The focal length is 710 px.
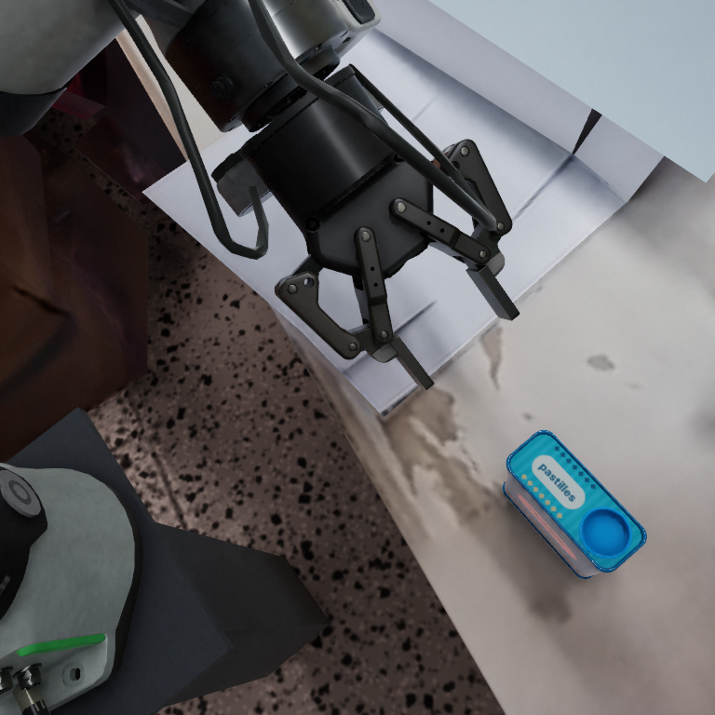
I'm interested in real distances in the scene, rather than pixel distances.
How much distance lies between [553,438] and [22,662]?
35.0 centimetres

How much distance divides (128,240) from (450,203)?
0.92 metres

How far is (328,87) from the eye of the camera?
0.694 feet

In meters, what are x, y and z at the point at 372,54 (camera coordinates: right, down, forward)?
(0.014, -0.274, 0.637)

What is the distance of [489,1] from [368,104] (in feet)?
0.79

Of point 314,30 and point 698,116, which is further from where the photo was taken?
point 698,116

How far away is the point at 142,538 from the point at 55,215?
788mm

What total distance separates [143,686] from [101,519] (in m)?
0.12

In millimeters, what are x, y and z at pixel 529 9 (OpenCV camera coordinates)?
(130, -264, 535)

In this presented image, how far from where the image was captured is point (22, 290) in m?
1.02

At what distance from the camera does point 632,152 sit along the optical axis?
0.54 m

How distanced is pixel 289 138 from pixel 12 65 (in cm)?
12.9

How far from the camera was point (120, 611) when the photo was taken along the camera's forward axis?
48.8 centimetres

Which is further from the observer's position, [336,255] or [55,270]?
[55,270]

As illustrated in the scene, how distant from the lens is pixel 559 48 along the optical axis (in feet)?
1.70

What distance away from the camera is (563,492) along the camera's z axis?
397mm

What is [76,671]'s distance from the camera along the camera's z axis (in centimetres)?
48.1

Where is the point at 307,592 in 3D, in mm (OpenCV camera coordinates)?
(-80, 380, 1140)

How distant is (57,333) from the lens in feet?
3.56

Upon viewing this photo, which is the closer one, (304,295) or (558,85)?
(304,295)

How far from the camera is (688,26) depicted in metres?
0.51

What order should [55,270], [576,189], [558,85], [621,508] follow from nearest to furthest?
[621,508], [558,85], [576,189], [55,270]

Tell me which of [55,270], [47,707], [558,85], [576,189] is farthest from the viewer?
[55,270]
